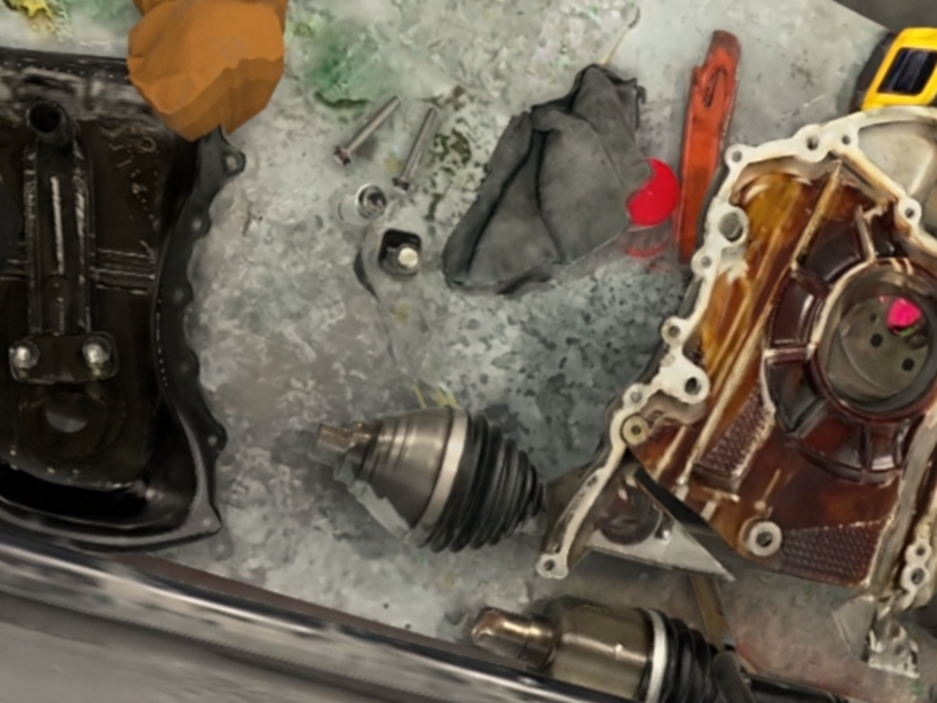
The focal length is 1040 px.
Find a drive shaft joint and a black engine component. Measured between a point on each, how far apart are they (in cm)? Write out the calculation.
Drive shaft joint: at (390, 464), depth ≈ 70.8 cm
Black engine component: at (68, 394), depth ≈ 70.0 cm
Offset across the image ≈ 22.1 cm
Depth offset = 70.8 − 70.0 = 0.8 cm
Distance = √(offset across the image² + depth offset²) = √(22.1² + 0.8²) = 22.1 cm
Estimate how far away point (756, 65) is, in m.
0.823
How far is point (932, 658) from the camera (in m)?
0.924
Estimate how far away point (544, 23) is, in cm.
78.1
